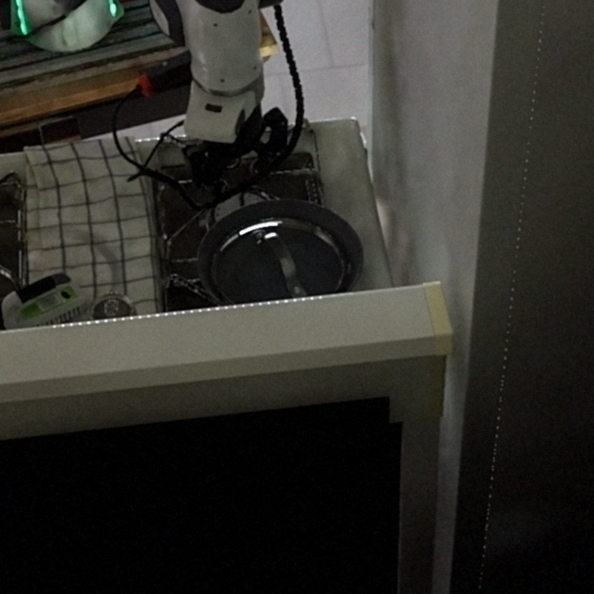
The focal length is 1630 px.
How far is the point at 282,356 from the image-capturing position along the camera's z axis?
5.425 feet

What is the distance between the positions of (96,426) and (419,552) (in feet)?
1.564

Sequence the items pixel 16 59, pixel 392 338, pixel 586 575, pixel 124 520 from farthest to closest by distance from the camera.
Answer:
1. pixel 16 59
2. pixel 586 575
3. pixel 124 520
4. pixel 392 338

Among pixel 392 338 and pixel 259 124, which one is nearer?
pixel 392 338

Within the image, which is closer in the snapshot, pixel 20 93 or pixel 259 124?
pixel 259 124

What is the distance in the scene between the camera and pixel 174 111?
2.731m

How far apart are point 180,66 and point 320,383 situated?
52.2cm

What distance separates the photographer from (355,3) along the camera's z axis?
3.920 meters

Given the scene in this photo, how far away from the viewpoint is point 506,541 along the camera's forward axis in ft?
6.377

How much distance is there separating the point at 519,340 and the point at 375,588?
51.9cm

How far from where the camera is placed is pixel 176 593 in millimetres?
2007

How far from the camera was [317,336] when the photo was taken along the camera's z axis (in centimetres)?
166.4

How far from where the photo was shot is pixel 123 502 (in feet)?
6.105

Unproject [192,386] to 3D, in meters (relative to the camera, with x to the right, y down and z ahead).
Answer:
(-0.111, 0.095, 1.721)

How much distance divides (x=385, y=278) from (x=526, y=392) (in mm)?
380

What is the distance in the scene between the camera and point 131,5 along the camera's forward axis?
2709 mm

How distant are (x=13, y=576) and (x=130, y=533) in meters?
0.159

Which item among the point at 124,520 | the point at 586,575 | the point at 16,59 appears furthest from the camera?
the point at 16,59

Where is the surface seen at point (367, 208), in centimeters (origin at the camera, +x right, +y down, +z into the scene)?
(9.3, -11.7, 215.6)

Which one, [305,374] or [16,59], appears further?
[16,59]

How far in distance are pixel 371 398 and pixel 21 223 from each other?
2.151 feet

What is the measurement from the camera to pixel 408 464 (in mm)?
1870

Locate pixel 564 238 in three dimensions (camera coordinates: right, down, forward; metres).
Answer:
(0.256, -0.056, 1.568)
